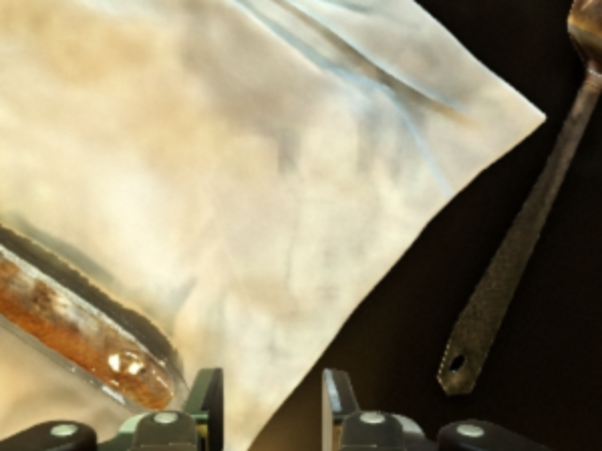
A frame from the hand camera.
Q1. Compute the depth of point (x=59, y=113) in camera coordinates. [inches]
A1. 12 inches

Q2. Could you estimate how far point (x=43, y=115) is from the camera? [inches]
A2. 12 inches

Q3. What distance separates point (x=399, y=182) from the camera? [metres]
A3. 0.32 metres

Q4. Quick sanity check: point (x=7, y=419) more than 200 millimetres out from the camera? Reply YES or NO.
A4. YES

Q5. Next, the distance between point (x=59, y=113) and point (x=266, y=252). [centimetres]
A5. 11 centimetres

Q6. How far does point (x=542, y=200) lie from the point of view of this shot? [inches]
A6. 13 inches

